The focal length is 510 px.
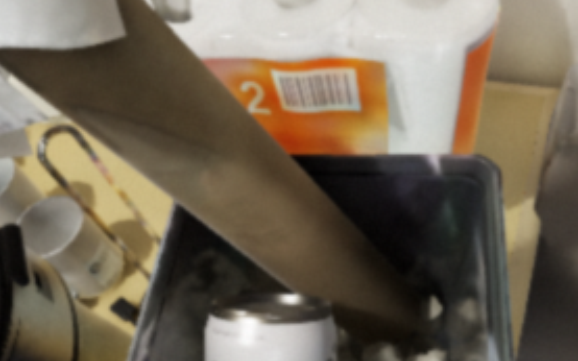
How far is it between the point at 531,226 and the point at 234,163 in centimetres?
50.9

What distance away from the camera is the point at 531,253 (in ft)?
1.89

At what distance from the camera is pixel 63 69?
15.2 cm

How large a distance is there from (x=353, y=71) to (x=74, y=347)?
284 millimetres

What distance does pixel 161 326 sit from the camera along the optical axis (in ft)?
0.70

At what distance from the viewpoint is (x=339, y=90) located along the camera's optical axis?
0.43 m

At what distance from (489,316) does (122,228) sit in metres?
0.59

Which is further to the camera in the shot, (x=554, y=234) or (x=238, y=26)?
(x=554, y=234)

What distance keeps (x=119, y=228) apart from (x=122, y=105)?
57.4 centimetres

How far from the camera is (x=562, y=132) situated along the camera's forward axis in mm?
574

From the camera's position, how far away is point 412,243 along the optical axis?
0.28 m

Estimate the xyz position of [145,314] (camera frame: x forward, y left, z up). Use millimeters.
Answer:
(202, 59, -55)

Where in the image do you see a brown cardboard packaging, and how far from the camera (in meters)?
(97, 46), 0.152 meters

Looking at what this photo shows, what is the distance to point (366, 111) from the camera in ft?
1.46

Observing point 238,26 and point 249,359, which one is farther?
point 238,26

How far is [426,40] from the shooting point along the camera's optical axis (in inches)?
14.66

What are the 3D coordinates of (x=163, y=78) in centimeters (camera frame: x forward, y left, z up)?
(16.5, 3.9, 3.1)
